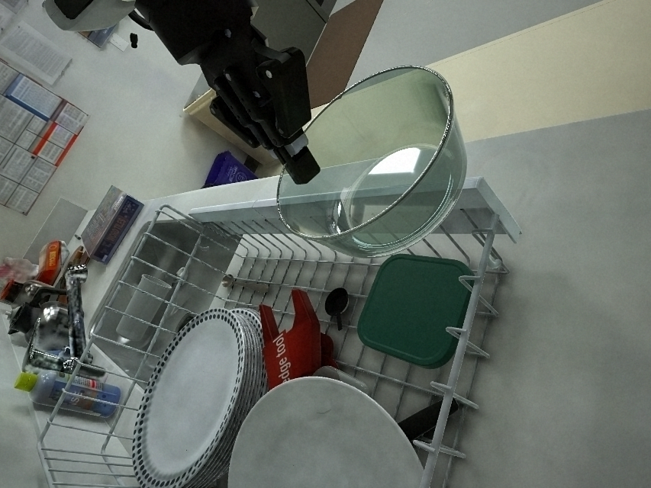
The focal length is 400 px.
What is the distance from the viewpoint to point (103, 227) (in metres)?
1.487

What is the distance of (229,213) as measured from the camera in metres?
0.644

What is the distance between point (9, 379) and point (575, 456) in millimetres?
1145

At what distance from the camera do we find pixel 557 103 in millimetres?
1511

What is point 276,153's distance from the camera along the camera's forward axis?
33.7 centimetres

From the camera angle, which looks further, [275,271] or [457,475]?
[275,271]

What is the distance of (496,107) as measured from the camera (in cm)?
170.2

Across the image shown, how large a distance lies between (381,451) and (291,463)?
0.109 meters

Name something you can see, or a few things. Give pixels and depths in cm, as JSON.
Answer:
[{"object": "puzzle box", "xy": [114, 234], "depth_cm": 146.6}, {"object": "white wire dish rack", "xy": [475, 195], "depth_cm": 34.1}, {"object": "white plate", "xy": [180, 416], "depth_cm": 58.9}, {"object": "clear bowl", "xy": [392, 138], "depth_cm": 35.5}]

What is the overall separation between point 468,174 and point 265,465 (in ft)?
1.390

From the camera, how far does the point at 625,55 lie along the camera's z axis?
4.649 feet

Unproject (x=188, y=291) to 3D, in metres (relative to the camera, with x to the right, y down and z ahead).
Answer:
(-0.432, 0.149, 1.249)

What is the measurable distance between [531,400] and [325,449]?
0.203 m

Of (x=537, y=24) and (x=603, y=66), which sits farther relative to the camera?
(x=537, y=24)

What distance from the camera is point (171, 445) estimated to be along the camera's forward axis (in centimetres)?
56.8

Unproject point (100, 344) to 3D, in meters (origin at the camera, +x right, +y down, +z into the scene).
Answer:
(-0.683, 0.304, 1.199)

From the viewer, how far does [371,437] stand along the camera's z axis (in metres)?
0.389

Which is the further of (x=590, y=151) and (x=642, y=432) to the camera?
(x=590, y=151)
